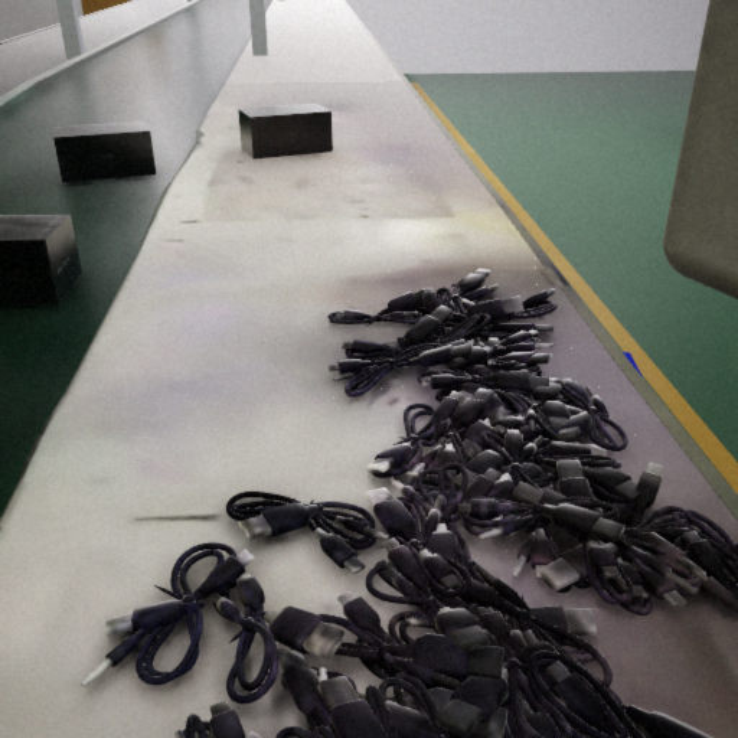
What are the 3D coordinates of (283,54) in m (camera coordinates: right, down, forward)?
(-0.237, -0.872, 2.112)

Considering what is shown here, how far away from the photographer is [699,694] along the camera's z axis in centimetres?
30.1

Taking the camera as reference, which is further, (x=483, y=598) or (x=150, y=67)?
(x=150, y=67)

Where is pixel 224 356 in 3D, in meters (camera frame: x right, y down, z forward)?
(-0.104, -0.009, 0.549)

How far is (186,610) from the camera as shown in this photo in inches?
12.96

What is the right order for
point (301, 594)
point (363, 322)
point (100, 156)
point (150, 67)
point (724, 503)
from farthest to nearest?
point (150, 67)
point (100, 156)
point (363, 322)
point (724, 503)
point (301, 594)

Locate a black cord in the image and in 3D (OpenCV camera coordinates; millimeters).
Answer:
(515, 345), at (102, -17, 530)

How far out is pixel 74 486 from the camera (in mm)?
417

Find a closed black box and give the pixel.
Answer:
(94,160)

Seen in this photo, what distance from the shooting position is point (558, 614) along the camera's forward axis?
0.33m

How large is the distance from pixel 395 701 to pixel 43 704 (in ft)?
0.45

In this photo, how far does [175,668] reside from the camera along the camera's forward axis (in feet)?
1.02

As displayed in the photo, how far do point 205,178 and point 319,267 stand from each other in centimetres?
35.2

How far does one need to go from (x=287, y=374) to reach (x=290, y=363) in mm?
15

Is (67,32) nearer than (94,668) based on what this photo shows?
No

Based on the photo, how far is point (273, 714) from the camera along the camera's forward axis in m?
0.29

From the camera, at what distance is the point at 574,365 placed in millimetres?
537

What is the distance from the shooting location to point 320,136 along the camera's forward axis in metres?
1.08

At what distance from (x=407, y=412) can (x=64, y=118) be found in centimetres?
113.9
